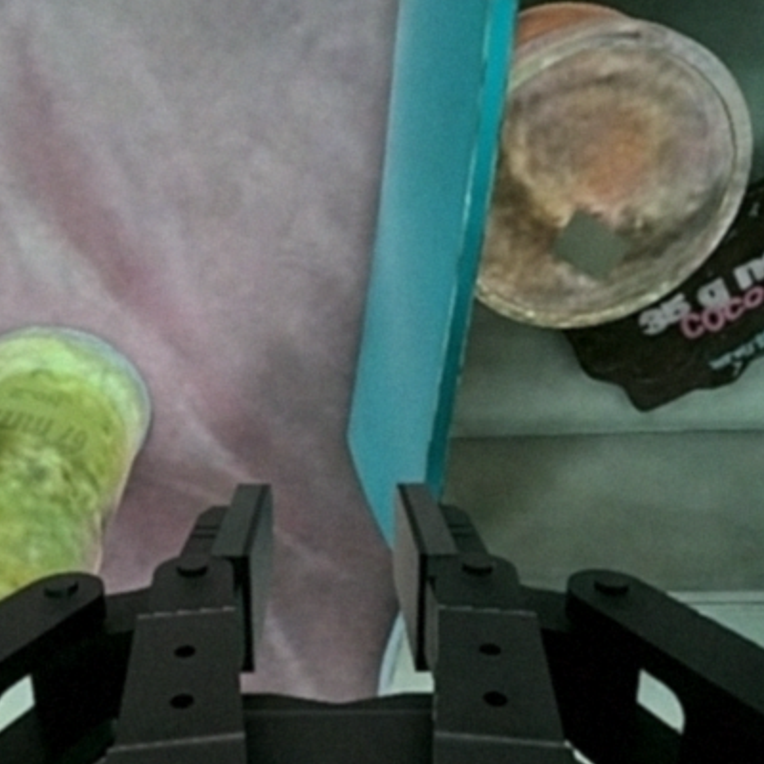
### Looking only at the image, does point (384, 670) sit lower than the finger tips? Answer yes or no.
Yes

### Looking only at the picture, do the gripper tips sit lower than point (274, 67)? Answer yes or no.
Yes

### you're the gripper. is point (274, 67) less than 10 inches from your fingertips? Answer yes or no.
Yes

